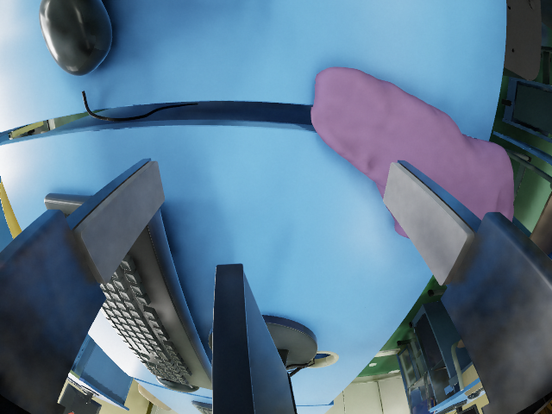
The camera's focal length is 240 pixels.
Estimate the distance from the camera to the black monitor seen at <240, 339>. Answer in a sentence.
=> Along the camera's viewing axis, the black monitor seen at <240, 339> is 96 mm out.
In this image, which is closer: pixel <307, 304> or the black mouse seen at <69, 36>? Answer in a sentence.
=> Out of pixel <307, 304> and the black mouse seen at <69, 36>, closest to the camera is the black mouse seen at <69, 36>.
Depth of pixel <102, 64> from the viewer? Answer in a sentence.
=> Pixel <102, 64> is at a depth of 139 mm.
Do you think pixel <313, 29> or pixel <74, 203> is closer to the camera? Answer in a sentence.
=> Of pixel <313, 29> and pixel <74, 203>, the shallower in depth is pixel <313, 29>.
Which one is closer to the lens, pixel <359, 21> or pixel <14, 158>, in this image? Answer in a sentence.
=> Between pixel <359, 21> and pixel <14, 158>, the one that comes first in depth is pixel <359, 21>.
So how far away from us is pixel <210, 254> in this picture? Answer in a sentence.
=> The picture puts pixel <210, 254> at a depth of 229 mm.
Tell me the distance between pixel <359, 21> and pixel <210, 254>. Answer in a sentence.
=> From pixel <359, 21> to pixel <210, 254> it is 234 mm.
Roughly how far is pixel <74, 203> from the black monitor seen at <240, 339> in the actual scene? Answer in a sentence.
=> Measured point to point, pixel <74, 203> and the black monitor seen at <240, 339> are 213 mm apart.
